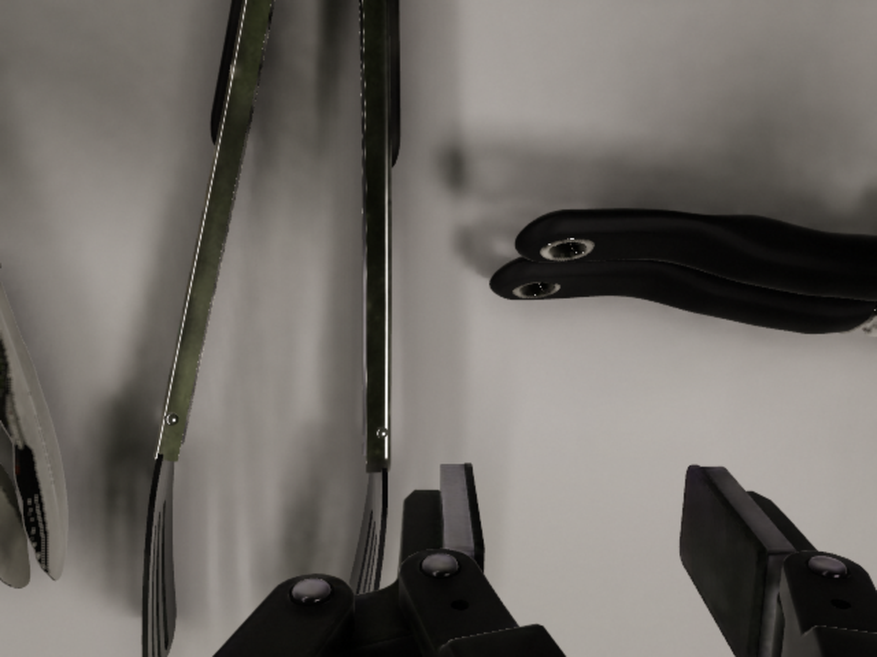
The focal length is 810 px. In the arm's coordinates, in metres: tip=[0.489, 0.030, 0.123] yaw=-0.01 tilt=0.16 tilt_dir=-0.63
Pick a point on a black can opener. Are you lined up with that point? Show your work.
Black can opener: at (648, 262)
Where the gripper would land: (471, 327)
Gap right in the picture ~ 0.053 m
Gap up in the picture ~ 0.027 m
Picture right, in the arm's axes = (cos(yaw), sin(yaw)) = (cos(-0.01), sin(-0.01)) = (1.000, -0.010)
Picture up, in the arm's axes = (-sin(yaw), cos(yaw)) = (0.010, 1.000)
Move = gap right * picture right + gap up * picture up = 0.053 * (1.000, -0.010) + 0.027 * (0.010, 1.000) = (0.053, 0.026) m
Target = tip + move = (0.489, 0.030) + (0.053, 0.026) = (0.542, 0.056) m
Distance to move = sqrt(0.053**2 + 0.026**2) = 0.059 m
Lined up (within 0.02 m)? 0.059 >= 0.02, so no
